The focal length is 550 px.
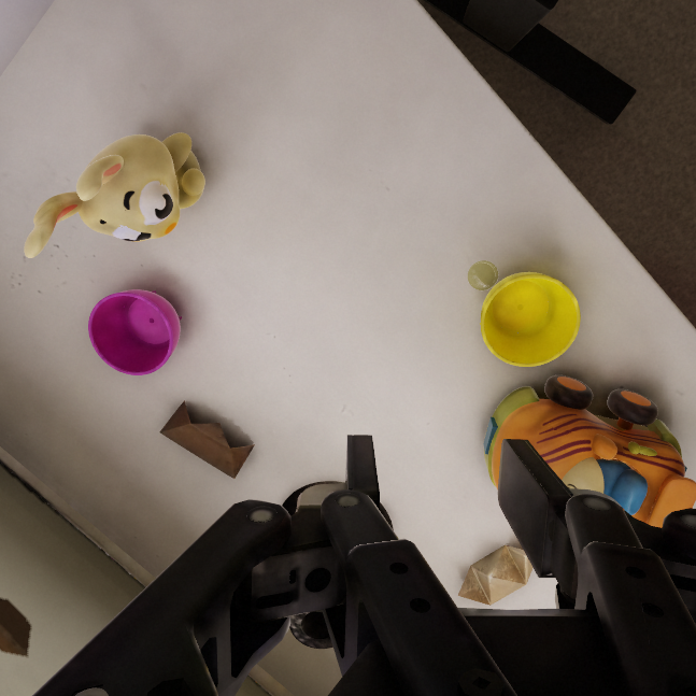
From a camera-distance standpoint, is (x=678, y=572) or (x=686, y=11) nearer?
(x=678, y=572)

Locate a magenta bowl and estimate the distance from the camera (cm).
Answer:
(155, 346), 40.2 cm

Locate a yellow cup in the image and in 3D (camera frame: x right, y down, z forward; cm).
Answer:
(540, 301), at (12.6, -3.0, 36.0)

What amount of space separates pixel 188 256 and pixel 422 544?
0.28 meters

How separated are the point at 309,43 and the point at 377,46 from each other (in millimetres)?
41

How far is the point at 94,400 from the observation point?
428 mm

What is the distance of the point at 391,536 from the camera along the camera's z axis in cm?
10.7

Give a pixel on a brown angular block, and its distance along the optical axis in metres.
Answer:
[212,448], 0.404 metres

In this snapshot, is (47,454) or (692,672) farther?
(47,454)

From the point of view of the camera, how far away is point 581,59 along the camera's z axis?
102.1 centimetres

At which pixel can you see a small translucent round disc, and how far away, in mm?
(477, 274), 354 mm

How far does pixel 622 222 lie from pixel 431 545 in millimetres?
972

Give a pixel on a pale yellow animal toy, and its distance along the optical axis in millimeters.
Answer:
[142, 207], 277 millimeters

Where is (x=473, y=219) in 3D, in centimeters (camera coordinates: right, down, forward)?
(8.1, -8.2, 34.9)

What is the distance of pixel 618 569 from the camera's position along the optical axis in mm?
92

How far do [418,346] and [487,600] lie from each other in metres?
0.21

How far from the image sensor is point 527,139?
0.33 metres

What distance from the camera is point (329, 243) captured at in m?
0.36

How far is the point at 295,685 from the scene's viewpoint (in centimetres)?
50.8

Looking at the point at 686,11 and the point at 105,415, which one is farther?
the point at 686,11

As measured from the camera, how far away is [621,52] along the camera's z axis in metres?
1.04

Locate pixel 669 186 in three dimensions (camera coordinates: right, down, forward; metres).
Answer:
(0.658, -0.331, 1.117)
